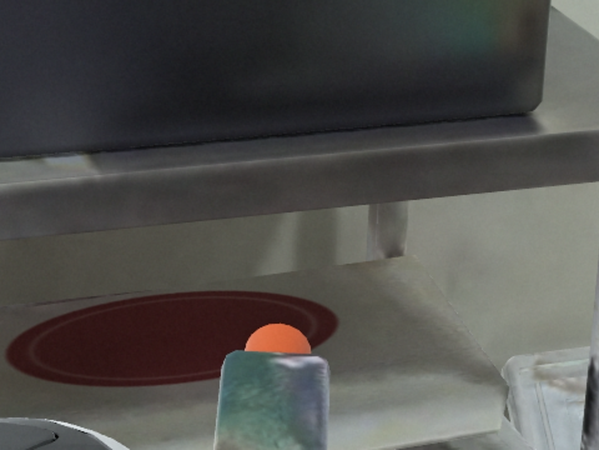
Does pixel x=367, y=128 lie beyond 200 cm of the camera? (yes/no)
=> no
the depth at pixel x=245, y=331, in centimetres?
=> about 182 cm
What's the depth of pixel x=570, y=281 in this frame, in centimetres?
=> about 227 cm
Which one's nearer, pixel x=160, y=68 or pixel x=488, y=233?
=> pixel x=160, y=68
Distance of pixel x=44, y=160 from the lens, in centimetres?
=> about 146 cm
Please report the distance between the lens and pixel x=15, y=229. I need it in centimetres.
=> about 144 cm
